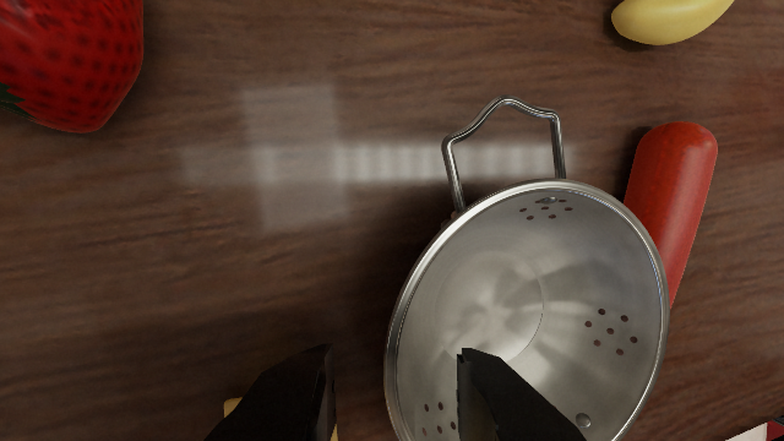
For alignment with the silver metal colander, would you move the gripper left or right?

right

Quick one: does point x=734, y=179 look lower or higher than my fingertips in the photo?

higher

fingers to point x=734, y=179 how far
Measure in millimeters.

196

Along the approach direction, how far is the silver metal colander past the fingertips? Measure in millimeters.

48

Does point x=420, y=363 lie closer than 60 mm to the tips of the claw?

yes

